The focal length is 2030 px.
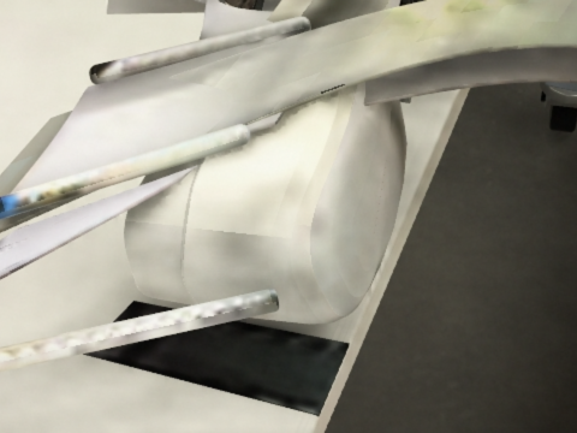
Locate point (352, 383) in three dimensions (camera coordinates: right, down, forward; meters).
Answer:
(0.064, 0.167, 2.031)

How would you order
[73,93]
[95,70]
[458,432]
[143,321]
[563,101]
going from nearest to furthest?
[143,321] → [95,70] → [73,93] → [458,432] → [563,101]

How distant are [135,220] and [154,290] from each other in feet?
0.14

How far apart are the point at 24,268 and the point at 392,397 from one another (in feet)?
3.55

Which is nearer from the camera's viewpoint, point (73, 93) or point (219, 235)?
point (219, 235)

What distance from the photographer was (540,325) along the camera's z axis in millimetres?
2105

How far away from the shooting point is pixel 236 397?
91.1 cm

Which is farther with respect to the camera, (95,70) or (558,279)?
(558,279)

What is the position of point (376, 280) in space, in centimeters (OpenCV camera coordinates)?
(4.2, 3.1, 97.4)

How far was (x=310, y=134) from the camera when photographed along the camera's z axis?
34.86 inches

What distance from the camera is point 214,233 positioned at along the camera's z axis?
2.872 feet

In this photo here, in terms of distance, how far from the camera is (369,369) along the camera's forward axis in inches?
80.55

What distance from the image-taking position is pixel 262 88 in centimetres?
90.2

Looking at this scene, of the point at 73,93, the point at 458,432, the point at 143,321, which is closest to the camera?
the point at 143,321

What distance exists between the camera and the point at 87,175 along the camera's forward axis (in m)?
0.88

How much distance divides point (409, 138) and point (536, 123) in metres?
1.33

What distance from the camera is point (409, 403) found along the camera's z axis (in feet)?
6.60

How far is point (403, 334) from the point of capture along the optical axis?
208.7 centimetres

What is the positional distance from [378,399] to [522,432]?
0.478 feet

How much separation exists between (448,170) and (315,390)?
1.40 m

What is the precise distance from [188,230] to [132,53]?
25.2cm

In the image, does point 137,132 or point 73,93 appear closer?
point 137,132

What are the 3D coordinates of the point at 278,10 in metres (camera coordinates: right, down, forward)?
(-0.005, -0.097, 0.954)
